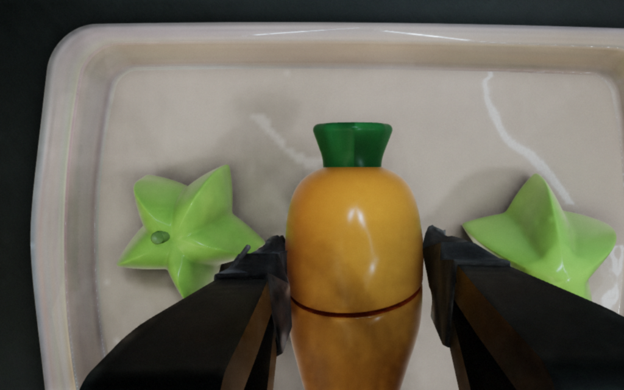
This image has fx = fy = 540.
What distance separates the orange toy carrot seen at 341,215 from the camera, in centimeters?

12.7 cm

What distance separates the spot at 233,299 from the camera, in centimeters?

10.5 cm

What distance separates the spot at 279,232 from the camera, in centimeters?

19.5 cm

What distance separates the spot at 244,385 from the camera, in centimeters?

9.0 cm

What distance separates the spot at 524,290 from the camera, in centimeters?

10.1 cm

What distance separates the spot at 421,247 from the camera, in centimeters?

13.7 cm

